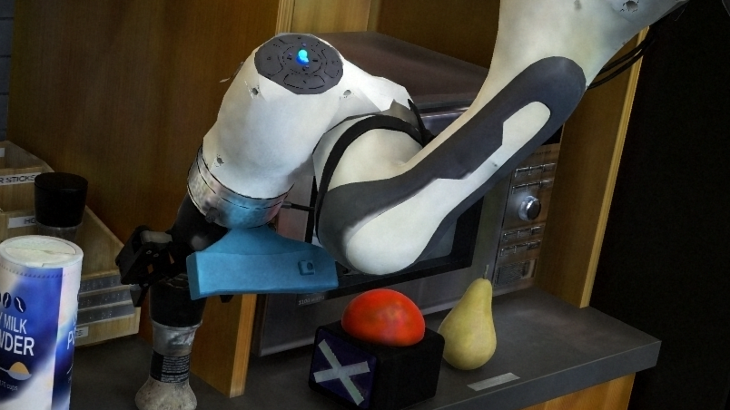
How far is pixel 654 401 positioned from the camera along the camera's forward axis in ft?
5.900

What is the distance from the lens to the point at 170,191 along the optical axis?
1475 mm

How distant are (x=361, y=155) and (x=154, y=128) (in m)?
0.422

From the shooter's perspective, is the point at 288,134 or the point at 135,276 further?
the point at 135,276

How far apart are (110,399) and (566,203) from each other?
70.9 centimetres

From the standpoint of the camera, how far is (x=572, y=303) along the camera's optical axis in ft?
6.050

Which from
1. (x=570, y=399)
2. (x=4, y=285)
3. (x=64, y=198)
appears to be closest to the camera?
(x=4, y=285)

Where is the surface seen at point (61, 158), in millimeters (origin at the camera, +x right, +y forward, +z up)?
(-358, 1630, 55)

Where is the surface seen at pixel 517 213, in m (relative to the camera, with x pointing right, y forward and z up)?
(0.194, 1.760, -0.011)

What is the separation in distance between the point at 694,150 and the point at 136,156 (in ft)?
2.257

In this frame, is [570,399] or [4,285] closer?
[4,285]

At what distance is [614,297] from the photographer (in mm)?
1828

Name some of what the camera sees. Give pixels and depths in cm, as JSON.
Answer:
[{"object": "pear", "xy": [467, 325], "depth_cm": 157.0}, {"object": "pepper grinder", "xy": [64, 202], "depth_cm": 151.1}, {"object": "black box", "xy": [377, 378], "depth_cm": 141.6}]

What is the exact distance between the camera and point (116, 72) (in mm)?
1523

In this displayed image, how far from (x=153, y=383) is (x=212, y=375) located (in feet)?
0.326

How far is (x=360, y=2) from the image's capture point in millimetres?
2047

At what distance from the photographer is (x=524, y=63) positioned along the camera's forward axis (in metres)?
1.043

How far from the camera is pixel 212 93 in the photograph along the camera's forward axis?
4.594 ft
